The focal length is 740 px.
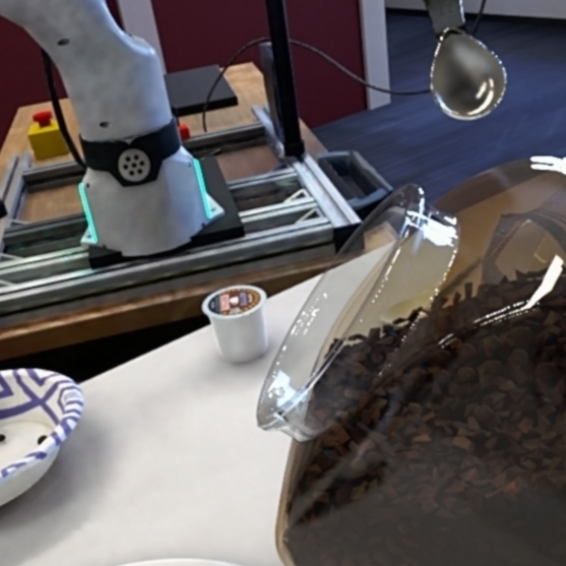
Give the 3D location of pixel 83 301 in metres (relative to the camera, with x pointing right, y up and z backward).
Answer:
(-0.242, -0.023, -0.902)

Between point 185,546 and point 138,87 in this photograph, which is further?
point 138,87

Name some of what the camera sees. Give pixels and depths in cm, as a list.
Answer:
- metal scoop (465,92): 49.5 cm
- coffee pod (233,325): 55.9 cm

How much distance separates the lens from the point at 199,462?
479mm

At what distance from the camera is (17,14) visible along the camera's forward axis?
2.495 feet

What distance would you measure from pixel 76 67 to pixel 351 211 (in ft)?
1.207

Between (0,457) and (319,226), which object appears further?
(319,226)

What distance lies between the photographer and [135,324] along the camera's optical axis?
0.905 m

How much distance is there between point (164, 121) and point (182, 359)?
38.3 cm

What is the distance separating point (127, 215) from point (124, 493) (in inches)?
19.27

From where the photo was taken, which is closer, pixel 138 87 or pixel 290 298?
pixel 290 298

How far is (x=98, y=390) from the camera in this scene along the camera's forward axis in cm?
57.1

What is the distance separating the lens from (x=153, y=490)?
462 mm

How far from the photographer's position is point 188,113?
1618mm

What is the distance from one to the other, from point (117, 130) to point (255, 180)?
31.0 cm

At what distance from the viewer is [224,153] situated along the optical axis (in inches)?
53.56

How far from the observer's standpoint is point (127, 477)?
0.477 meters

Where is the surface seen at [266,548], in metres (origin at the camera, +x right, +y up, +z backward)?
(-0.009, -0.149, -0.407)
